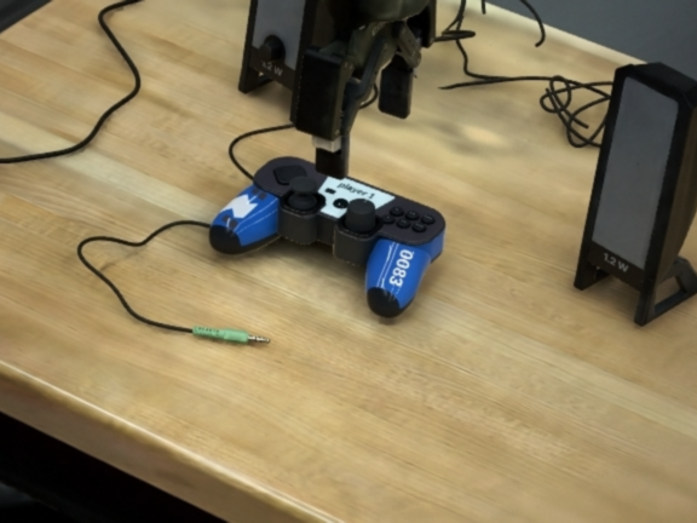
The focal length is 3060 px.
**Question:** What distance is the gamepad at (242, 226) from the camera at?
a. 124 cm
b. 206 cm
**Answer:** b

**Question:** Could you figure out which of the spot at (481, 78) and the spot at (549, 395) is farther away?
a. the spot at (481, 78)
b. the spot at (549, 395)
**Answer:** a

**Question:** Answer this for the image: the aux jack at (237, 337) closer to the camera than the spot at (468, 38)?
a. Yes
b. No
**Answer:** a

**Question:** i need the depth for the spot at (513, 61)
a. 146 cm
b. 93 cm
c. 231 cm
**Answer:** c

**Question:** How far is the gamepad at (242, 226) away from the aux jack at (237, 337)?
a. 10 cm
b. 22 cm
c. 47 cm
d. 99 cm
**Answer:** a

